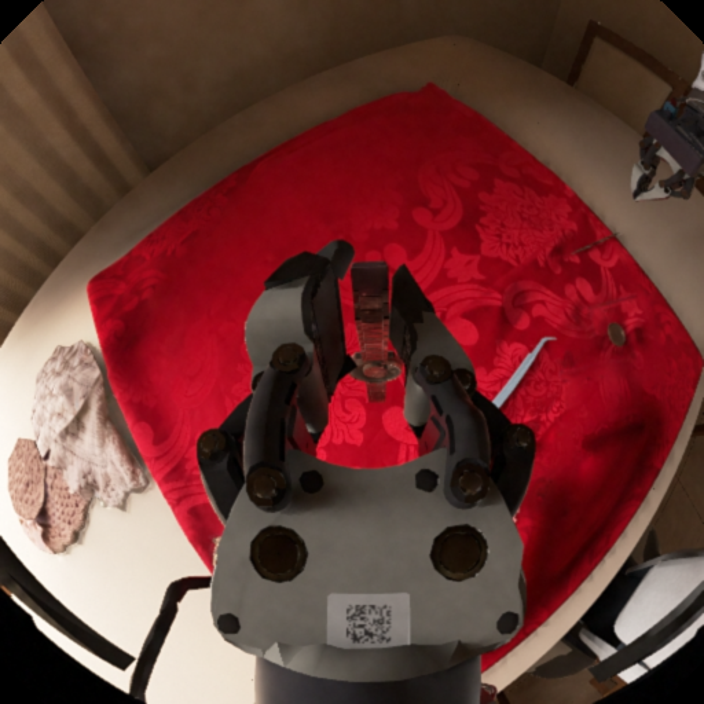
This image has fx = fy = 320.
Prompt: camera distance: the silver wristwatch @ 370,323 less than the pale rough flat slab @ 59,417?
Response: Yes

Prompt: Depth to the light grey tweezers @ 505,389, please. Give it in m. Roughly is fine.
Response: The camera is 0.32 m from the light grey tweezers @ 505,389.

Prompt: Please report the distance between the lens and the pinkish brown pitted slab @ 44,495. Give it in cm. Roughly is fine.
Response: Around 30 cm.

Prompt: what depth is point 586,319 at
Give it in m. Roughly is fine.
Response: About 0.34 m.

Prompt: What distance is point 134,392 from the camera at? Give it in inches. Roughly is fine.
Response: Somewhere near 13 in.

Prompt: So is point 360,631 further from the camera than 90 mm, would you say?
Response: No

